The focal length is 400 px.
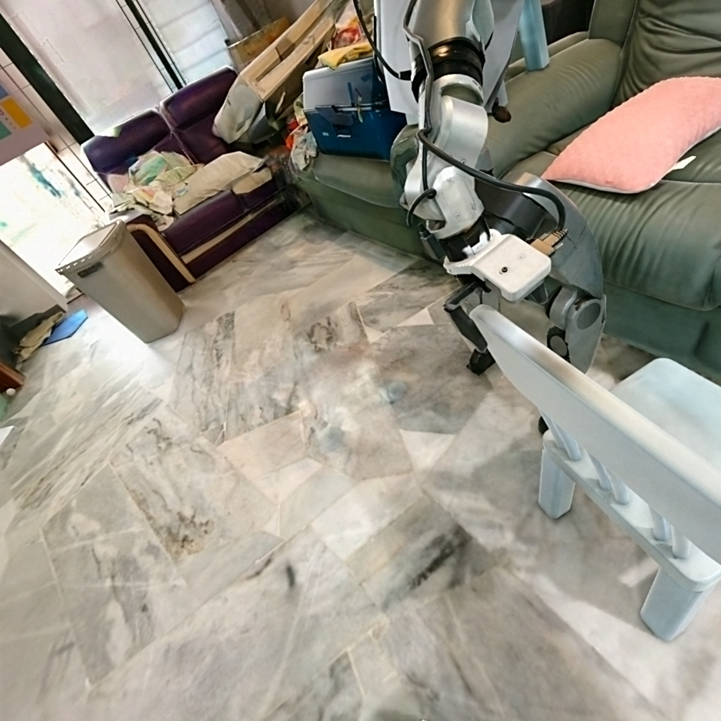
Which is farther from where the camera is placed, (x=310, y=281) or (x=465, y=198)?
(x=310, y=281)

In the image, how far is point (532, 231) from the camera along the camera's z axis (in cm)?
63.4

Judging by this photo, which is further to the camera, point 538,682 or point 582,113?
point 582,113

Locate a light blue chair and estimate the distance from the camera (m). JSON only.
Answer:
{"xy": [644, 463], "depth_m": 0.366}

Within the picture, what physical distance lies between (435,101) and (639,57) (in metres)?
1.184

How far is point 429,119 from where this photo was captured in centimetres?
34.3

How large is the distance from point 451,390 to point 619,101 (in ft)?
3.216

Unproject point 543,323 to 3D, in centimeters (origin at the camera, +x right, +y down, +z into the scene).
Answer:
(60.4, -12.1, 131.1)

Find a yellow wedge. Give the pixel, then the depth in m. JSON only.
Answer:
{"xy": [342, 56], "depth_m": 1.474}

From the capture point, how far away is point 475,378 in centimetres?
126.5

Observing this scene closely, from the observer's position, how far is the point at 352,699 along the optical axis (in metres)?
0.828

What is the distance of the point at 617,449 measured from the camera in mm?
406

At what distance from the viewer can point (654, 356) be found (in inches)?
42.99

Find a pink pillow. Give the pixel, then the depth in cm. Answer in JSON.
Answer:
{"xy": [686, 114], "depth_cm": 85.0}

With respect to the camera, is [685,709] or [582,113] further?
[582,113]

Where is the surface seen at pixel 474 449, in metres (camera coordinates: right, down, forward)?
(0.314, 0.247, 1.102)

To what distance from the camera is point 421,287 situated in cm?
168.4

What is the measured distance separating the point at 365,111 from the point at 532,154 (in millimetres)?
632

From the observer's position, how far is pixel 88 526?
1456 millimetres

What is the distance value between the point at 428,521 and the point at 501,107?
100.0cm
